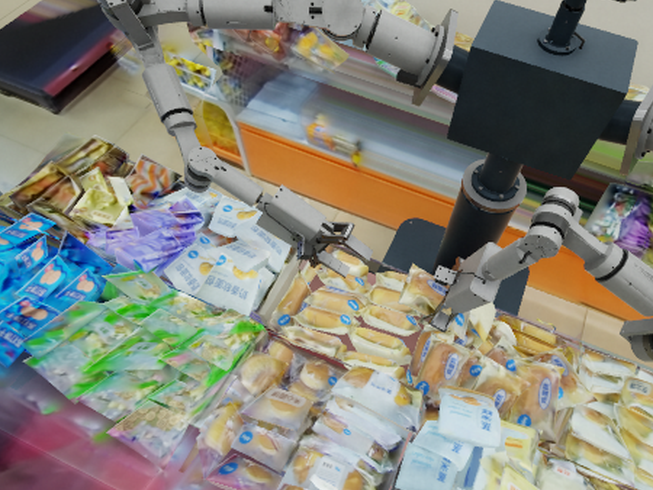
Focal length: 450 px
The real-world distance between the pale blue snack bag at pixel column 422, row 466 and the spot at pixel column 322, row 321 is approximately 44.0 centimetres.
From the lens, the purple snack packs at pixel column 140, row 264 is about 94.4 centimetres away.
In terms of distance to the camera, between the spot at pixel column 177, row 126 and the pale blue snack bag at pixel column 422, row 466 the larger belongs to the spot at pixel column 177, row 126.
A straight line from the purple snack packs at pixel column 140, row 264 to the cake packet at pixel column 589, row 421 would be 93.1 centimetres long.
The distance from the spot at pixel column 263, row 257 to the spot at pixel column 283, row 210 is 22.0 centimetres.
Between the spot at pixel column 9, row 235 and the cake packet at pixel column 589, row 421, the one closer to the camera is the cake packet at pixel column 589, row 421.
